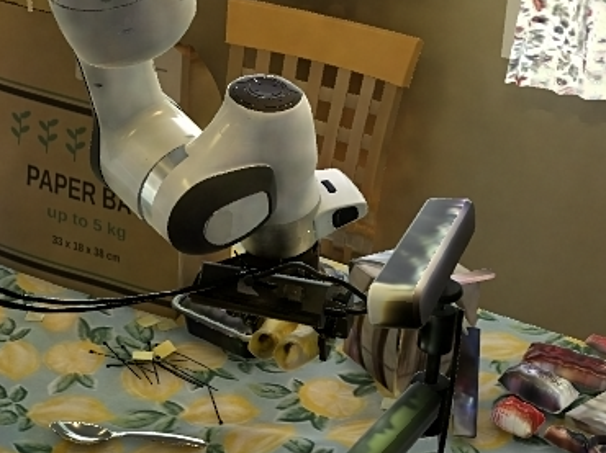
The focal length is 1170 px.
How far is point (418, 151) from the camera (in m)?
2.302
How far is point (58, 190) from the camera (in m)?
1.572
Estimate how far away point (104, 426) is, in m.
1.311
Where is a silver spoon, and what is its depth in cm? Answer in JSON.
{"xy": [97, 434], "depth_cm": 129.3}
